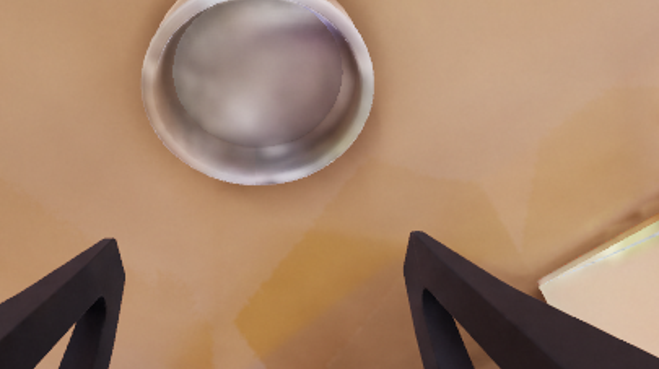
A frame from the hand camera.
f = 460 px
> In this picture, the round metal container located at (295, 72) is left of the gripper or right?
right
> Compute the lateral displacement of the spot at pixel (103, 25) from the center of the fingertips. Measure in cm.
5.6 cm left
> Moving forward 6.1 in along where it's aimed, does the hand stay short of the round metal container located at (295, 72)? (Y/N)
N
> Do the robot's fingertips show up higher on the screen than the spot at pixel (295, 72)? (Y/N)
N
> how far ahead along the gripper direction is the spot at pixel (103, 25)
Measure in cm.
7.8 cm
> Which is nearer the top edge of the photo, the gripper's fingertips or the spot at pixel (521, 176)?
the spot at pixel (521, 176)
